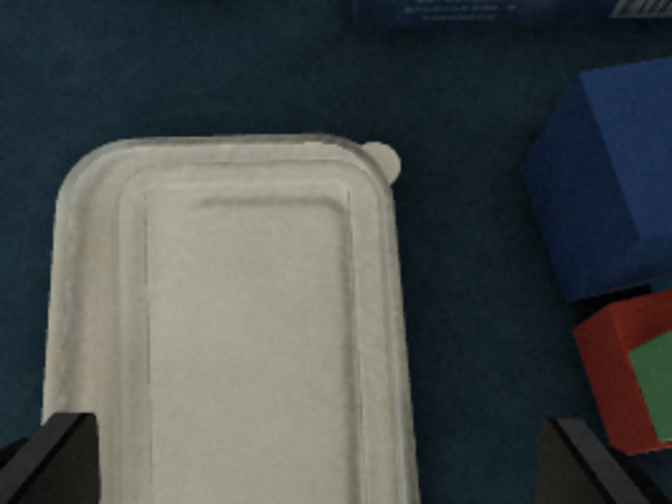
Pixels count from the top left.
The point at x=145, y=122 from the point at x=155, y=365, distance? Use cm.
12.8
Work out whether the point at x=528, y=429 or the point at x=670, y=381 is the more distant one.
point at x=528, y=429
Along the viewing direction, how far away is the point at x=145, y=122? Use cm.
32.1
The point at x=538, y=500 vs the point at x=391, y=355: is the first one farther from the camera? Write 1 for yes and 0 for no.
0
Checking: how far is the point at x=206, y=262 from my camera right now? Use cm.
24.5
